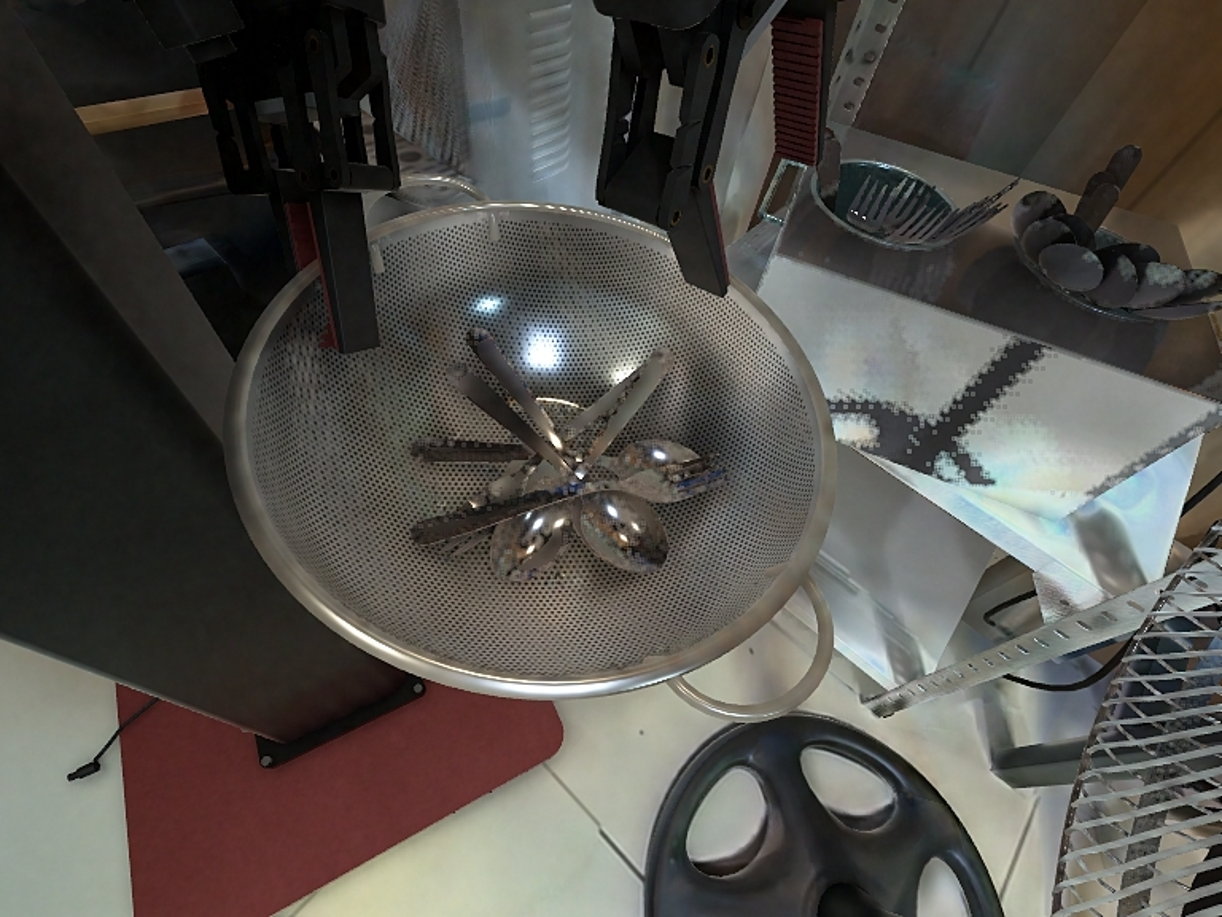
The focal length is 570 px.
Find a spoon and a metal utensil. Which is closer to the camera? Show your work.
Spoon: pixel (1038, 210), depth ≈ 39.6 cm
Metal utensil: pixel (424, 535), depth ≈ 30.1 cm
Compare the depths: 30.1 < 39.6
Closer: metal utensil
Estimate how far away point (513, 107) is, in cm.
52.7
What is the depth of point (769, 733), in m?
0.75
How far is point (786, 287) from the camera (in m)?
0.41
